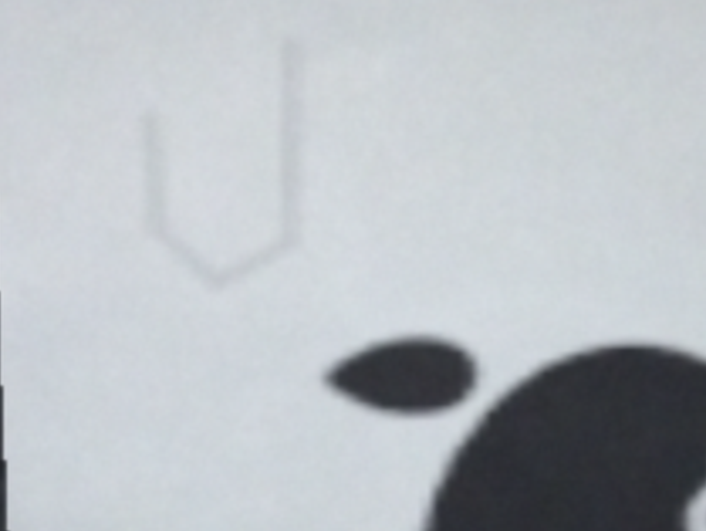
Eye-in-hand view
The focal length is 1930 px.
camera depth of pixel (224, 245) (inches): 3.1
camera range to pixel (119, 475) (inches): 3.2
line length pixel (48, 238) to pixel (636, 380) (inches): 1.0
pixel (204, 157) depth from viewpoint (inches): 3.1
